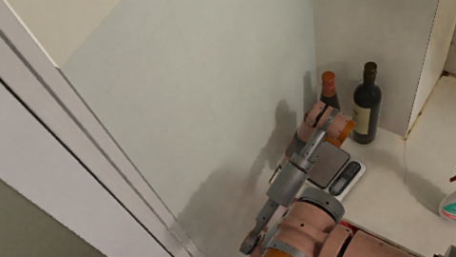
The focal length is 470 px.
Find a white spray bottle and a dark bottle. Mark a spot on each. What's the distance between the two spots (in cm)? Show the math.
White spray bottle: at (453, 209), depth ≈ 113.9 cm
Dark bottle: at (368, 118), depth ≈ 121.7 cm
Difference across the image ≈ 29.5 cm
Depth difference = 121.7 - 113.9 = 7.8 cm
Straight-line distance = √(difference across the image² + depth difference²) = √(29.5² + 7.8²) = 30.5 cm
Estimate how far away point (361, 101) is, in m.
1.167
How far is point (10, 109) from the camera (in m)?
0.514
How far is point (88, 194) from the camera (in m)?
0.686
